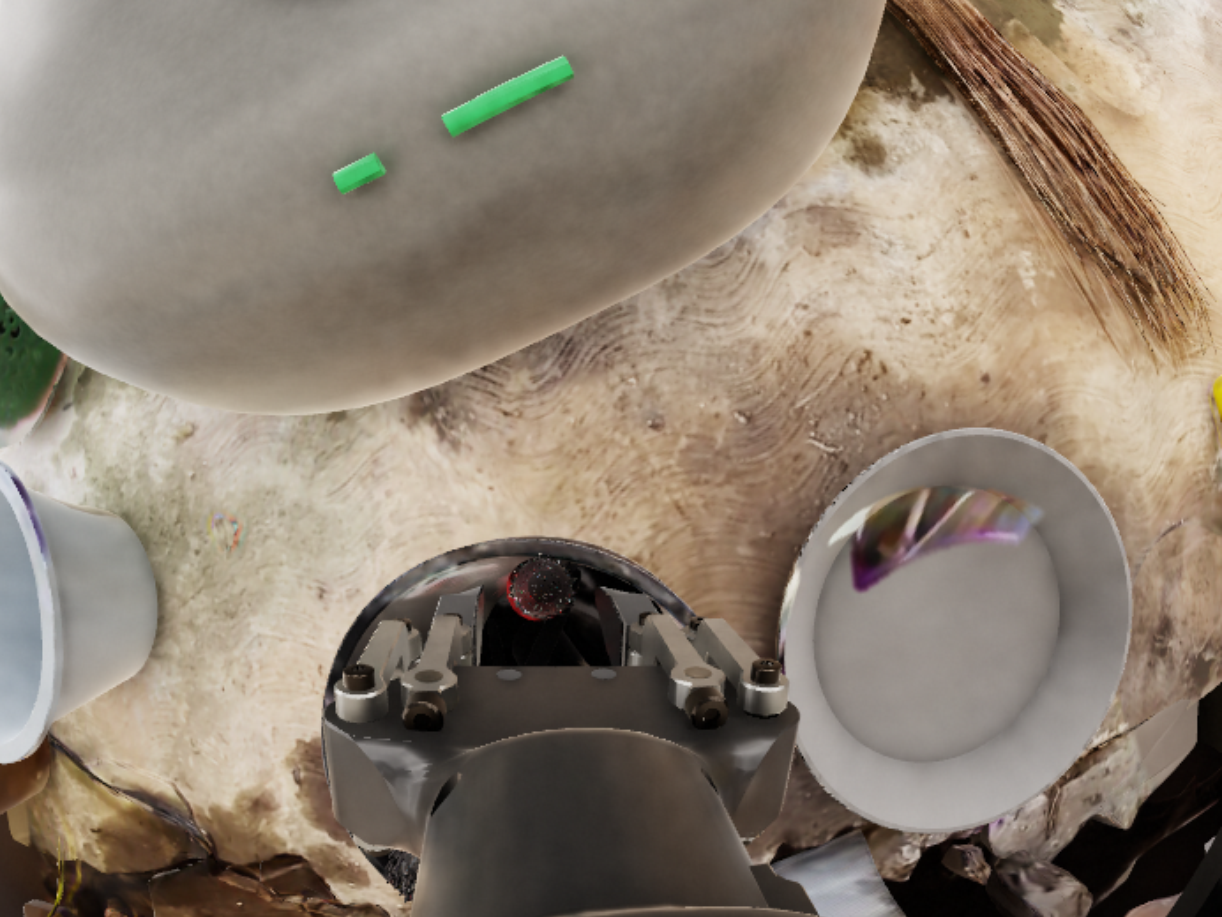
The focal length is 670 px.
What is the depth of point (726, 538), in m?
0.395
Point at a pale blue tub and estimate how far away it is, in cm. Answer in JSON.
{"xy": [60, 619], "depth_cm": 32.8}
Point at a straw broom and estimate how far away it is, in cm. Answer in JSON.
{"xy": [954, 27], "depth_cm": 34.9}
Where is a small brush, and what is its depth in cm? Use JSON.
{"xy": [532, 582], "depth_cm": 21.9}
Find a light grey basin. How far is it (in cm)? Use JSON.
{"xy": [883, 636], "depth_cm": 36.6}
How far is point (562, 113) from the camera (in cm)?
19.0
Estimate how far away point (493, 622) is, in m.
0.403
